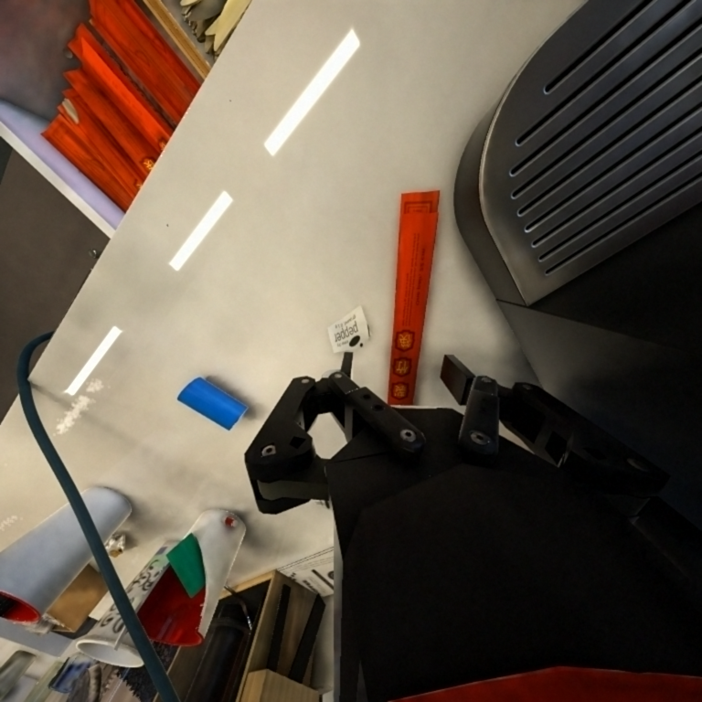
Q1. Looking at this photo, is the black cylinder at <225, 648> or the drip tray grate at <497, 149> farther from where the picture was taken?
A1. The black cylinder.

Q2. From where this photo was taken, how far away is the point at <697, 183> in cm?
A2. Roughly 11.1 cm.

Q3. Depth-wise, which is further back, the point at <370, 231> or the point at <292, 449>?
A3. The point at <370, 231>.

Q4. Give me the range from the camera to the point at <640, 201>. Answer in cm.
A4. Roughly 11.5 cm.

